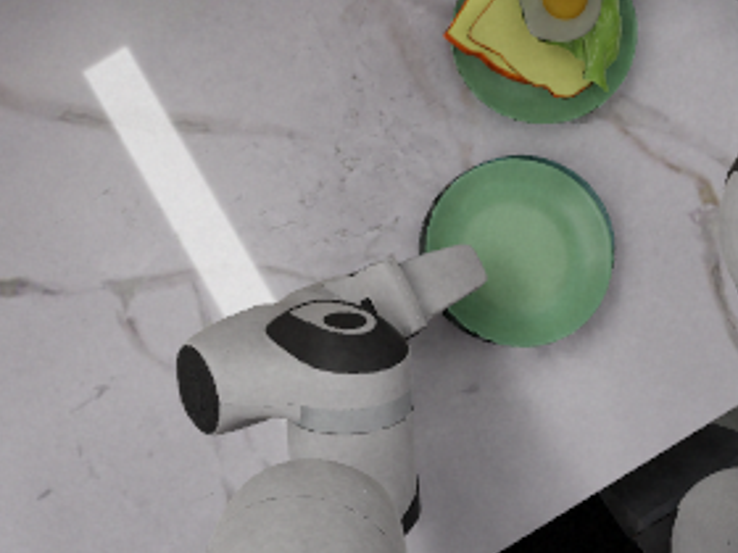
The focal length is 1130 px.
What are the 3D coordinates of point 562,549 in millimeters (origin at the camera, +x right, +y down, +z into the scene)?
(287, 404, 1684)

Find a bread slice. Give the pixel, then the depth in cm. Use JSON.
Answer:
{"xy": [510, 27], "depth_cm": 108.9}

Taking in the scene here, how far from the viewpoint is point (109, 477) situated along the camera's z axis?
1129mm

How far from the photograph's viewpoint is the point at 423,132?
1125mm

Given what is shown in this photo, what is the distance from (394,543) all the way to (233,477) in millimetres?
558

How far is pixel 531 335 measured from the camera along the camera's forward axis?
3.453ft

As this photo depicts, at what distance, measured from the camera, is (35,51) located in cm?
115.7

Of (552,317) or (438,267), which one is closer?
(438,267)

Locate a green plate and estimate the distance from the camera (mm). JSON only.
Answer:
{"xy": [533, 285], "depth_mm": 1073}

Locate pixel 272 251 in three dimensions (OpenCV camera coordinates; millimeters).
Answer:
(-96, -25, 1130)

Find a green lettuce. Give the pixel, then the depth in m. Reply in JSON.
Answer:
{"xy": [596, 64], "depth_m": 1.076}

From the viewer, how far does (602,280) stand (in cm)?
106.8

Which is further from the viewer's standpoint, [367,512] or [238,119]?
[238,119]

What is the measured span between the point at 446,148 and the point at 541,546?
0.79 meters

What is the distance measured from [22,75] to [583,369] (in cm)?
64.0

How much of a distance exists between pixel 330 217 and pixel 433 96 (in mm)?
158

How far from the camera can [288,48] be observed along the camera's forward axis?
3.736ft

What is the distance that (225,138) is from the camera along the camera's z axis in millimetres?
1139

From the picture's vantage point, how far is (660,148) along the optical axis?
110.9cm

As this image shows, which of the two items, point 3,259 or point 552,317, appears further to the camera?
point 3,259
